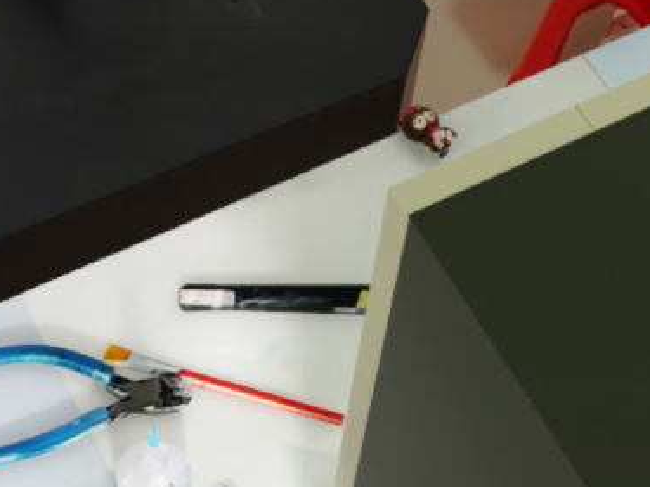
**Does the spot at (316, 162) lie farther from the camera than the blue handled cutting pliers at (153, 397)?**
yes

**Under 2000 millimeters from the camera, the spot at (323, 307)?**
yes

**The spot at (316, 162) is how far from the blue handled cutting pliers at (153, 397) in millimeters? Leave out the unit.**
827

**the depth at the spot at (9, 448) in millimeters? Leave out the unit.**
999

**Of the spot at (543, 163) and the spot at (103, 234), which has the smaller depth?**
spot at (543, 163)

